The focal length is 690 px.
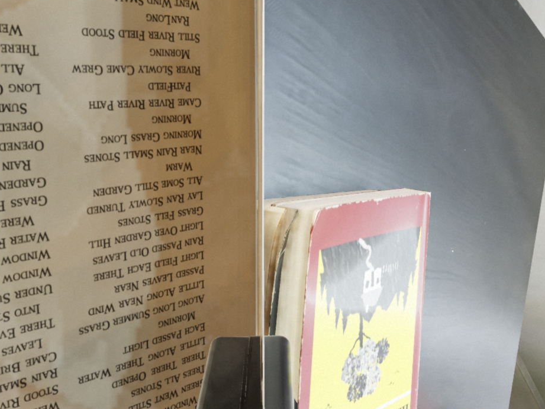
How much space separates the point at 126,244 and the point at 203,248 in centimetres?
2.7

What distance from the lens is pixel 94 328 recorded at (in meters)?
0.19

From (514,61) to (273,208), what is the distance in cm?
31.2

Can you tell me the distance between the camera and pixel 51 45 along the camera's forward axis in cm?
16.9

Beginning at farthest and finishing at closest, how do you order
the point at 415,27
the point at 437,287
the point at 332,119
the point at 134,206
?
1. the point at 437,287
2. the point at 415,27
3. the point at 332,119
4. the point at 134,206

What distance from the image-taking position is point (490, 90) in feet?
1.51

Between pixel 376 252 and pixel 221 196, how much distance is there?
0.337 feet

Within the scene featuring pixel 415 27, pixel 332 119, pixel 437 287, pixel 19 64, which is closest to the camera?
pixel 19 64

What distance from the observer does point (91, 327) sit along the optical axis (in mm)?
187

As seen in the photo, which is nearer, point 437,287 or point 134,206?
point 134,206

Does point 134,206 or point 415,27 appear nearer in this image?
point 134,206

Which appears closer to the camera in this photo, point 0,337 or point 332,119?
point 0,337

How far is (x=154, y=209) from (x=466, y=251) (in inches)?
12.07

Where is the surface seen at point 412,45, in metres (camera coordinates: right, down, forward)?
(0.074, -0.084, 0.366)

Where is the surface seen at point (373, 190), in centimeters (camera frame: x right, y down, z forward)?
(5.0, -0.7, 33.9)

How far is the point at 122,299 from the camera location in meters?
0.19

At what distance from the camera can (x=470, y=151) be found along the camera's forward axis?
1.455 ft

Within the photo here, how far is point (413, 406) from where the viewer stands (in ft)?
1.10

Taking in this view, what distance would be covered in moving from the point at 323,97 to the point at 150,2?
132 mm

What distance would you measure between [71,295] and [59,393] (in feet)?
0.09

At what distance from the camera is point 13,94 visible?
16.4 cm

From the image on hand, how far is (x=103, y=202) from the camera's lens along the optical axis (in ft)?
0.60

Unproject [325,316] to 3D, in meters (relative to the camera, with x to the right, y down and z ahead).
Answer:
(0.020, 0.043, 0.263)
